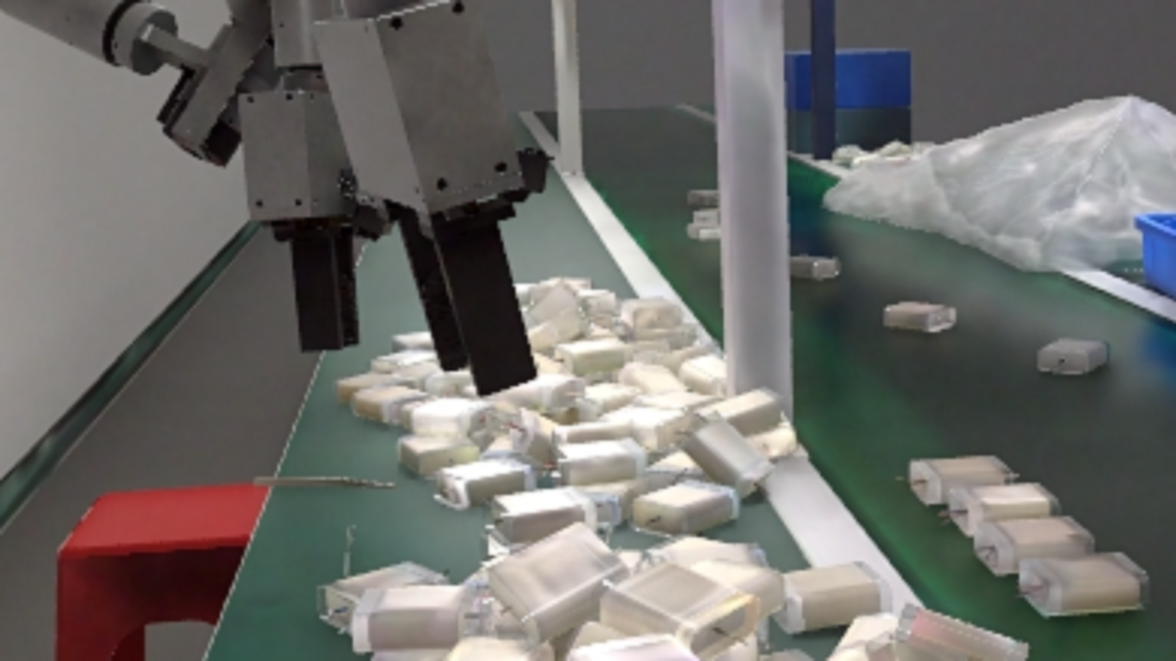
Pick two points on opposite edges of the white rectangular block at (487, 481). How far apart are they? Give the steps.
Actual span ≈ 6.6 cm
Opposite edges: (431, 494), (533, 472)
Span in the image = √((533 − 431)² + (494 − 472)²) = 104 px
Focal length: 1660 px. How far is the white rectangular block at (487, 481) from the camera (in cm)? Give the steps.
Depth = focal length × actual span / span in the image = 1660 × 6.6 / 104 = 105.3 cm
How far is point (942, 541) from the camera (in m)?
0.900
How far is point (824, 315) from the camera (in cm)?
158.1
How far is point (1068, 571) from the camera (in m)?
0.791
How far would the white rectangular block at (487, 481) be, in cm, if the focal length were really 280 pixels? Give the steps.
Depth = focal length × actual span / span in the image = 280 × 6.6 / 104 = 17.8 cm
